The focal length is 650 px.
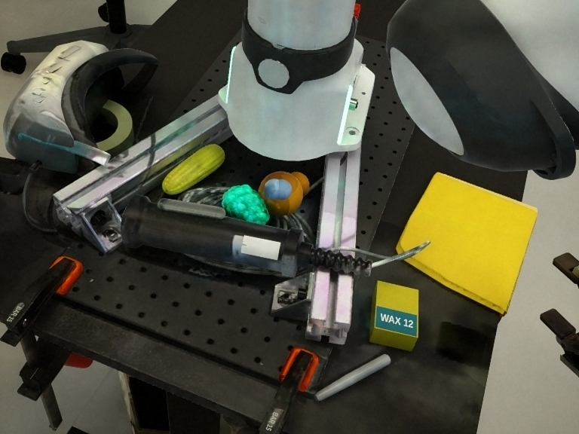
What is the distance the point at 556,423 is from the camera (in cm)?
142.5

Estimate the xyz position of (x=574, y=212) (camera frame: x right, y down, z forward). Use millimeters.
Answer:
(821, -14, 1863)

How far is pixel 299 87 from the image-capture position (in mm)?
685

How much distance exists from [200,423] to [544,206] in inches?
53.09

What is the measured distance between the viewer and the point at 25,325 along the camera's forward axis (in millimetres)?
615

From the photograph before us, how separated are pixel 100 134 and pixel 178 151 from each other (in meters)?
0.138

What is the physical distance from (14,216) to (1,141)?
47.65 inches

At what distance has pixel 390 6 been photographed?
44.16 inches

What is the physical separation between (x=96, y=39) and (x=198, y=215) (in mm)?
1427

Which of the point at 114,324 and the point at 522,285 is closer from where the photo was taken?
the point at 114,324

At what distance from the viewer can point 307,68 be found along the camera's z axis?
26.09 inches

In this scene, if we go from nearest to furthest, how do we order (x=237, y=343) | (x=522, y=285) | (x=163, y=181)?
(x=237, y=343) < (x=163, y=181) < (x=522, y=285)

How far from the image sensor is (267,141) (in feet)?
2.414

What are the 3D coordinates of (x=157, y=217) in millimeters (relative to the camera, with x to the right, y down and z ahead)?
(-137, 0, 674)

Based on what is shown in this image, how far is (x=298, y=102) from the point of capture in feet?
2.292

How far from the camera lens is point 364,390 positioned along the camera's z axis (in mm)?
638

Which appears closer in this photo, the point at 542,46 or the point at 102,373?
the point at 542,46
